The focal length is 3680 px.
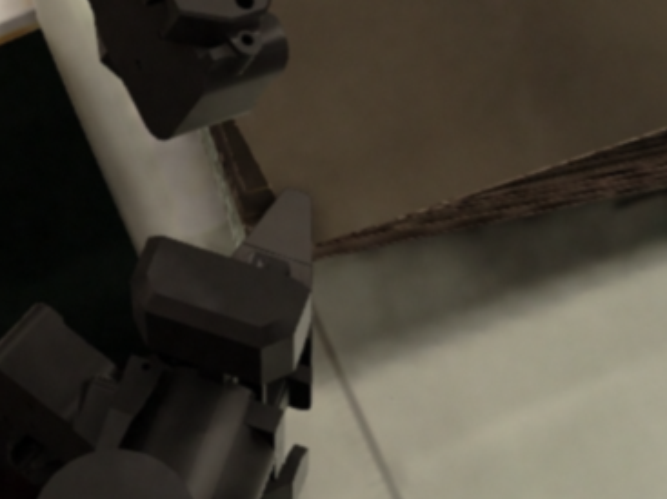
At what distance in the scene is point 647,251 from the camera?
1.575 meters

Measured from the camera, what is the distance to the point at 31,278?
2.367 meters

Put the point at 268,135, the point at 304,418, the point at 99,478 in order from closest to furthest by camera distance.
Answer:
the point at 99,478, the point at 268,135, the point at 304,418

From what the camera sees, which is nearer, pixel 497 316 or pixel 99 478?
pixel 99 478

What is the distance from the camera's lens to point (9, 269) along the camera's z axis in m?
2.369

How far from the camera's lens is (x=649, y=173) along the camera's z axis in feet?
5.139

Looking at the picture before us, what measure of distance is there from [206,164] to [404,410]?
0.141 meters

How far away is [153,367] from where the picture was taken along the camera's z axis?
1350mm

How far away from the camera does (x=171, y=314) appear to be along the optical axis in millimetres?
1294

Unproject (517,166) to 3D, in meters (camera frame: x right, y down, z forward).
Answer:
(0.071, -0.032, 1.417)

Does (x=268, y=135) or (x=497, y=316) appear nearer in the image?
(x=268, y=135)

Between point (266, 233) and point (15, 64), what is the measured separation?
1.053 metres

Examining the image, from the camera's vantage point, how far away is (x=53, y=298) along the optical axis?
2.362 m

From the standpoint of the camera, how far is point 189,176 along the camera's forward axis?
1586 mm

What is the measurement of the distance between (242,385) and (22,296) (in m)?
1.014

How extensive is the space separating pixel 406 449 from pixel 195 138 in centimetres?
16.8

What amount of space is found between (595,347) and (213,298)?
0.309m

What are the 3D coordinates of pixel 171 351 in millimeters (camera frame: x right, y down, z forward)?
(-58, 37, 1320)

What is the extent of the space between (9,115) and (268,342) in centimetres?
114.1

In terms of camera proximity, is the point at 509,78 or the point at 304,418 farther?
the point at 304,418

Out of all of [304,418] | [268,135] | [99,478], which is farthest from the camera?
[304,418]

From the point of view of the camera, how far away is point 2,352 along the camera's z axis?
4.456 ft

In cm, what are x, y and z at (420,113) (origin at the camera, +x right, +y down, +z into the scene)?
(3.4, -5.3, 142.6)
